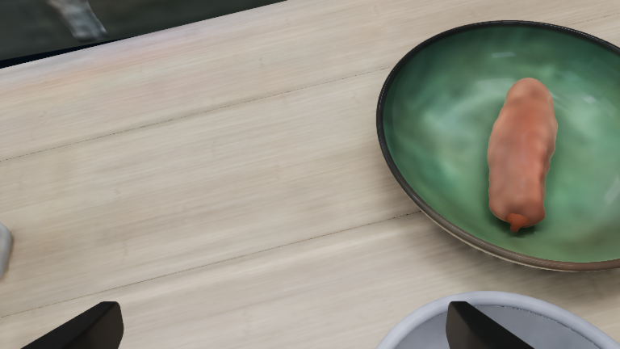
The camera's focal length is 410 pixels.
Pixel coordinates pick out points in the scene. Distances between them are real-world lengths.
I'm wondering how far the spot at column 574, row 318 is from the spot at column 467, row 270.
13.4 cm
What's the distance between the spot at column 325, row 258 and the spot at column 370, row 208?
5.2 cm
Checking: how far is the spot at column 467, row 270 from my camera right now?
27.2 cm
